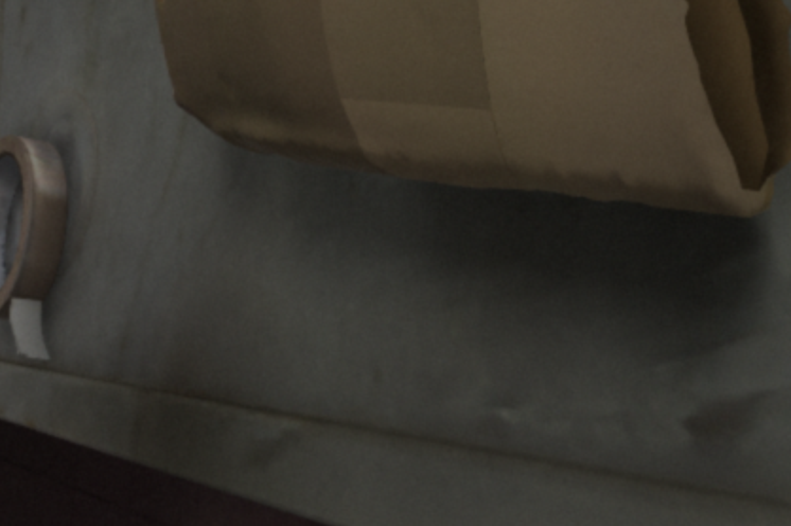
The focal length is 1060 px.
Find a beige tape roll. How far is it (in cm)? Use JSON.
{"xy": [48, 209], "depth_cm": 52.7}
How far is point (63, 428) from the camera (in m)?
0.50
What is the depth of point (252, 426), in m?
0.37
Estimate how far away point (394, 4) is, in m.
0.23
